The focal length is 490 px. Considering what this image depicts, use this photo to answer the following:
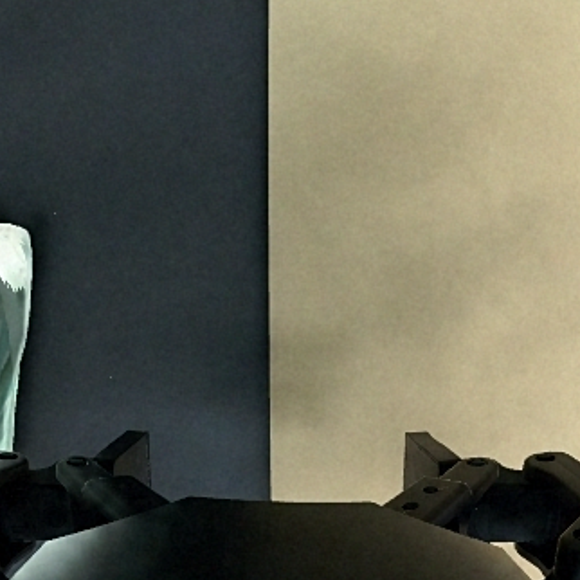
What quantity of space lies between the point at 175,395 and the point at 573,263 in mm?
196

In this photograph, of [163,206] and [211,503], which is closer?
[211,503]

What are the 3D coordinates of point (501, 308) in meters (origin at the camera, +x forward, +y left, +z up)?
(0.207, -0.096, -0.010)

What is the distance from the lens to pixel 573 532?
0.068 m

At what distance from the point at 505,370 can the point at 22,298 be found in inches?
8.68

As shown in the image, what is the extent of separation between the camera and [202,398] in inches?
8.13

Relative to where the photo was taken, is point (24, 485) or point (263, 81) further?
point (263, 81)

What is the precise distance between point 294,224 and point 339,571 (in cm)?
18.0

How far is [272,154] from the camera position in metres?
0.202

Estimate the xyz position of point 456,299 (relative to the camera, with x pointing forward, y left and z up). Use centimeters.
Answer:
(20.5, -7.3, -0.5)

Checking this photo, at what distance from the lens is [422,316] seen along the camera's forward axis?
0.672 ft

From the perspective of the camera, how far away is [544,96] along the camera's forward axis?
0.684ft

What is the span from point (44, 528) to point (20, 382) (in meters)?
0.123

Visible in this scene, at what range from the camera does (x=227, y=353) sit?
0.678 ft

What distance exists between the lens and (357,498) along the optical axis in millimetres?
203

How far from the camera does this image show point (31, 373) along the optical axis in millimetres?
205

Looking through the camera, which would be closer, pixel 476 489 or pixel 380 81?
pixel 476 489

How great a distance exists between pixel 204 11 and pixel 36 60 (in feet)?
0.298

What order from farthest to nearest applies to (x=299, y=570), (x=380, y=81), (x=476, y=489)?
(x=380, y=81), (x=476, y=489), (x=299, y=570)

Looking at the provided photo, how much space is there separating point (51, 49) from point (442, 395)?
253 mm

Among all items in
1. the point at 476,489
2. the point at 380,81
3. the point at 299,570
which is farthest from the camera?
the point at 380,81

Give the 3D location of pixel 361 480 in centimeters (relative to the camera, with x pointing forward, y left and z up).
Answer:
(20.4, -3.1, -8.5)

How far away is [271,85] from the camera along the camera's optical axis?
0.202 meters
